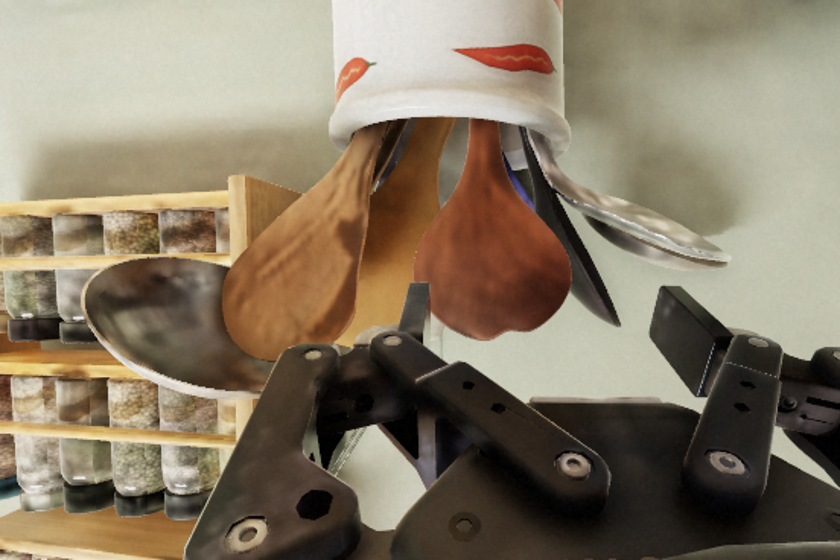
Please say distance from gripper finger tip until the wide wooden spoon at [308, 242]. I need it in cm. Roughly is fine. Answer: About 12 cm from the wide wooden spoon at [308, 242].
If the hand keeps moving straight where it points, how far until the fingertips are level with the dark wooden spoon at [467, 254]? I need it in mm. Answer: 20 mm or so.
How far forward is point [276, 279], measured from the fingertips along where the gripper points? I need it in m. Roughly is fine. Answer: Point [276, 279]: 0.05 m.
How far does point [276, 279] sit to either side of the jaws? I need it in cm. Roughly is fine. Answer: It comes to 12 cm left.
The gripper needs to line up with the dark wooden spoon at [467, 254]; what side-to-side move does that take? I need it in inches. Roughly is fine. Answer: My estimate is 1 in left.
